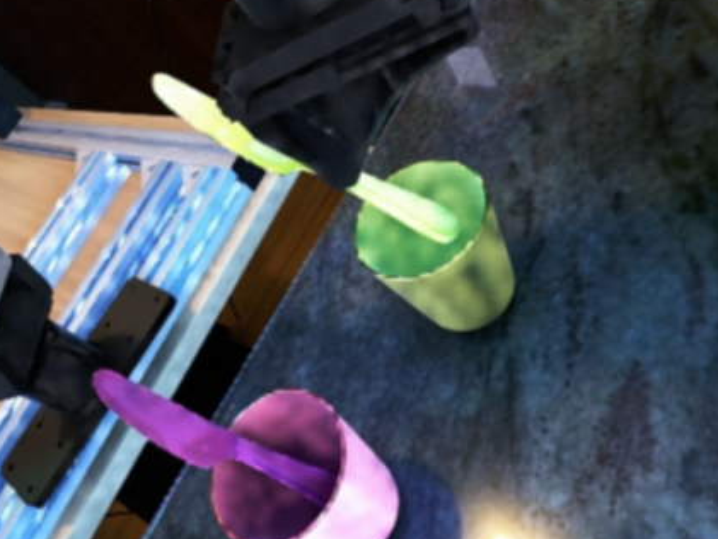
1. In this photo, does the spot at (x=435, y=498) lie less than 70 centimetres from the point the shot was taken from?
Yes
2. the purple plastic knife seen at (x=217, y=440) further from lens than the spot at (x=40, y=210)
No
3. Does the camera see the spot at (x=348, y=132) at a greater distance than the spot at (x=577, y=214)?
No
